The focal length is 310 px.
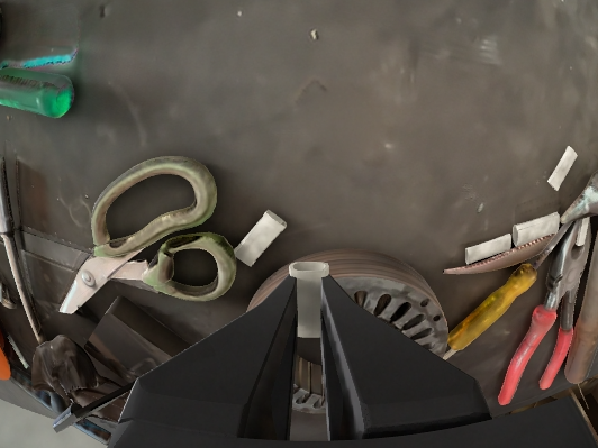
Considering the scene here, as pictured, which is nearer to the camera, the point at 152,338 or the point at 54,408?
the point at 152,338

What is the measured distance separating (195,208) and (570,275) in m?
0.258

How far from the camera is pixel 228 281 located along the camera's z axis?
0.171 meters

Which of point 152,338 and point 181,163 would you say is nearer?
point 181,163

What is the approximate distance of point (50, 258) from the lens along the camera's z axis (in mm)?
184

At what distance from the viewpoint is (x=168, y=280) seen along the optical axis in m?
0.173

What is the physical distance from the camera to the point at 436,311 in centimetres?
15.7

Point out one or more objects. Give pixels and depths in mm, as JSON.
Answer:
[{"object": "green handled scissors", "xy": [87, 279], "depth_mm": 183}, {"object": "red handled pliers", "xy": [572, 264], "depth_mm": 164}, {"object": "yellow screwdriver", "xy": [460, 341], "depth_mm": 186}]

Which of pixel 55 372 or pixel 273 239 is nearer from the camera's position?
pixel 273 239

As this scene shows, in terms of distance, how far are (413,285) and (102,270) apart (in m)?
0.191

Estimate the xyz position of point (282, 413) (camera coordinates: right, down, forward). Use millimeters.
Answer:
(-5, 55, 79)

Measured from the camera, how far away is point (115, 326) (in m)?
0.182

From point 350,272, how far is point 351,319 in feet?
0.286

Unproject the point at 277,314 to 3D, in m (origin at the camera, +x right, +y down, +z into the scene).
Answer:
(-0.005, 0.021, 0.069)

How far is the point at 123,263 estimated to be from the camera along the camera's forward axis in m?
0.176

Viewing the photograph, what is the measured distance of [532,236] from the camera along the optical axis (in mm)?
159

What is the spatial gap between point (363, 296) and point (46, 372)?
0.288m

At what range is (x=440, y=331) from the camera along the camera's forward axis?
164 millimetres
